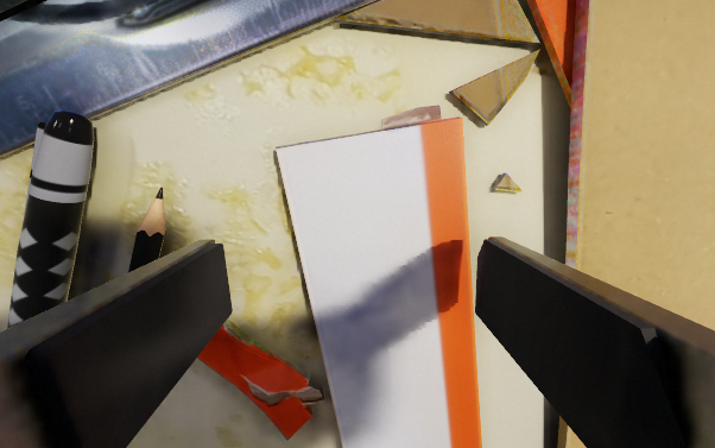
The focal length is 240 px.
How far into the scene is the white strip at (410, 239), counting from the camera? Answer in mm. About 82 millimetres.
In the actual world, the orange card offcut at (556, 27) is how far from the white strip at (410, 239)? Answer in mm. About 73 millimetres.
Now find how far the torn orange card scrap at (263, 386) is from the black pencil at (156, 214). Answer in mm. About 75 millimetres.
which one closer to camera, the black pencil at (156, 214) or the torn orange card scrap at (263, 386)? The black pencil.
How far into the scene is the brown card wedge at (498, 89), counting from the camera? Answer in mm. About 72 millimetres.
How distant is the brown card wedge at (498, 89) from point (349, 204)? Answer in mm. About 57 millimetres.
